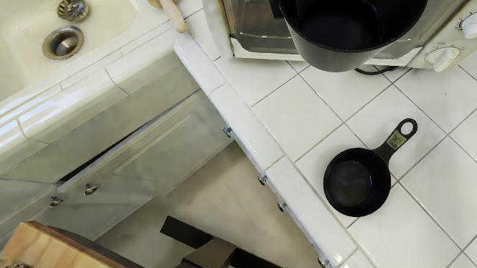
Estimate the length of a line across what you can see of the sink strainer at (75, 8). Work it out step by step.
Physical span: about 9.5 cm
Edge pixels: (55, 8), (87, 8)
Apparent span = 87 - 55 = 32 px
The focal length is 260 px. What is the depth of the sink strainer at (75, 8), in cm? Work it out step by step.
Distance = focal length * physical span / apparent span = 260 * 9.5 / 32 = 77.2 cm
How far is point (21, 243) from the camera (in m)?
0.468
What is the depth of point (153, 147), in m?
0.722
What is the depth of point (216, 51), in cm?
46.3
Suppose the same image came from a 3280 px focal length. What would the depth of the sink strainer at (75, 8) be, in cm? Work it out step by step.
Distance = focal length * physical span / apparent span = 3280 * 9.5 / 32 = 973.8 cm
